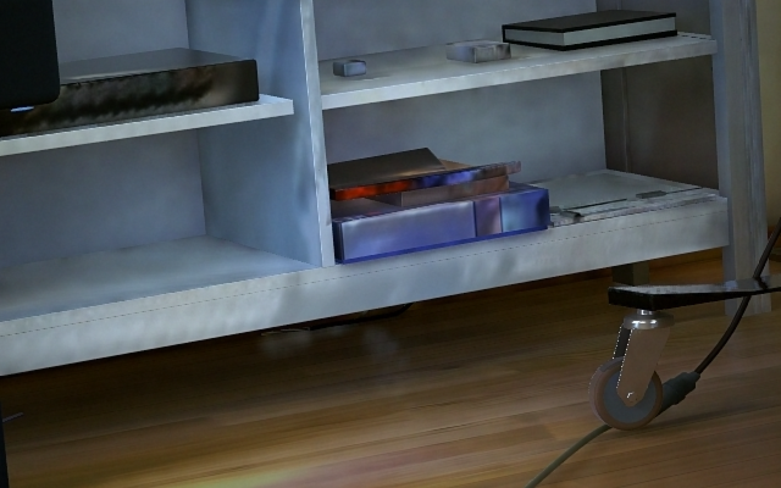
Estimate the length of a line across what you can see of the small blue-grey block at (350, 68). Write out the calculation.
True size ≈ 3.8 cm
Endpoints: (333, 68), (365, 68)
Size in the image = 365 − 333 = 32 px
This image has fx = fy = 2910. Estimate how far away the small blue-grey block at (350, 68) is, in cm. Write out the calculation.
Depth = focal length × true size / size in the image = 2910 × 3.8 / 32 = 345.6 cm
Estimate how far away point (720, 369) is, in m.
3.218
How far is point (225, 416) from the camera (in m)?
3.174
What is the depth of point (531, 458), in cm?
289.2
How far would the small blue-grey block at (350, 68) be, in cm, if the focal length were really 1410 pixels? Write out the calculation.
Depth = focal length × true size / size in the image = 1410 × 3.8 / 32 = 167.4 cm
